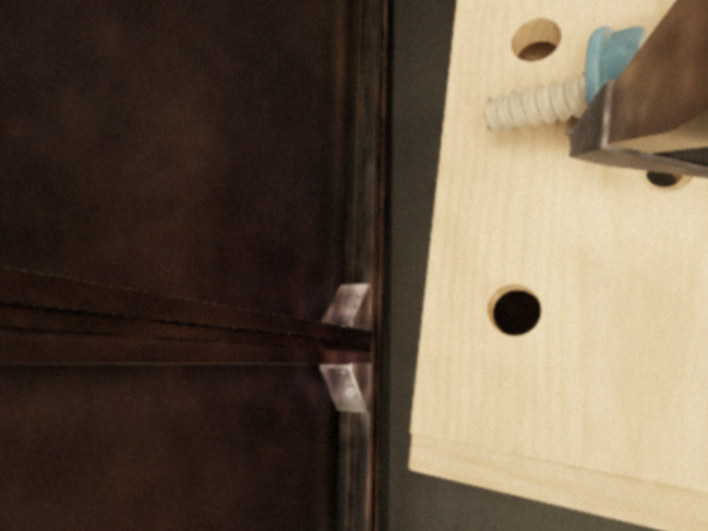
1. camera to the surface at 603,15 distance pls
153mm.
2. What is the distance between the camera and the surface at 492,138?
The depth is 160mm.
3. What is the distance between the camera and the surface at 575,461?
Depth: 132mm.
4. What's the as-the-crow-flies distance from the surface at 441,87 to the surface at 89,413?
I'd say 276mm.
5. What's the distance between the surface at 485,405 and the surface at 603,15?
Straight line: 133mm.
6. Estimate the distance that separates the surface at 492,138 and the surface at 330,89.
The distance is about 163mm.
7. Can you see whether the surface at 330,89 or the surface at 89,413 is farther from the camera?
The surface at 330,89 is more distant.
